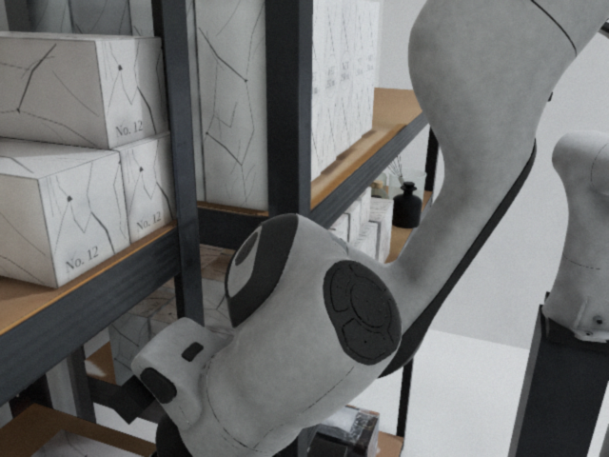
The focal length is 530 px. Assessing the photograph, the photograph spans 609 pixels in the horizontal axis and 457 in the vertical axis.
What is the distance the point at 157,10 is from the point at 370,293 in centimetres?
33.1

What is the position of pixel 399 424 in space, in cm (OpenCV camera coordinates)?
(40.0, 82.5, 222.1)

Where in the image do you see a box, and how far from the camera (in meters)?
[46,68], 0.429 meters

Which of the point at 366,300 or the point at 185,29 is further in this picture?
the point at 185,29

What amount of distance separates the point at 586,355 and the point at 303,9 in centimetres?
93.2

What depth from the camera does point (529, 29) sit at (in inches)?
13.02

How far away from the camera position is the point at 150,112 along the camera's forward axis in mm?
479

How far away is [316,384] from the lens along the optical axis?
329mm

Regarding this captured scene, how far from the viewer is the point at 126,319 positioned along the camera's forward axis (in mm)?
782

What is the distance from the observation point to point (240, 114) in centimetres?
60.3

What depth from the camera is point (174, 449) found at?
1.345 feet

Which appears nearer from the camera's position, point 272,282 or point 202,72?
point 272,282

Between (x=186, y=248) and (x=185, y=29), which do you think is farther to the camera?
(x=186, y=248)

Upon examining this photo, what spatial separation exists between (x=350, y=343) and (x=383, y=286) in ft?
0.192

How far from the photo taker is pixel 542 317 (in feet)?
3.823

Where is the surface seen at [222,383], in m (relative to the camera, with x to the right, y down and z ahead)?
(-0.058, 0.110, 0.373)

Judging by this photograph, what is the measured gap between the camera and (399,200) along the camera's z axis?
4.821 feet

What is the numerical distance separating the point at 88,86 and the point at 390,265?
0.296 metres
